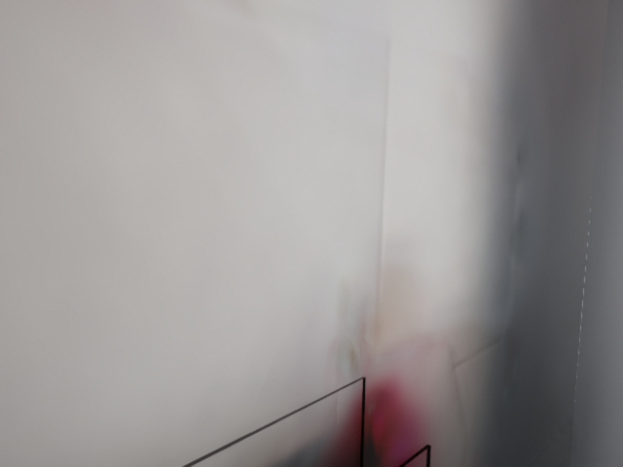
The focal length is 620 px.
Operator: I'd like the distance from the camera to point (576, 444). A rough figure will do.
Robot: 106 cm
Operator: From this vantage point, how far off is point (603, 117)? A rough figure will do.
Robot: 98 cm
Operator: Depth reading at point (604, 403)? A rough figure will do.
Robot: 120 cm
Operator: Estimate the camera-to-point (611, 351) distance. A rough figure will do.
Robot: 121 cm
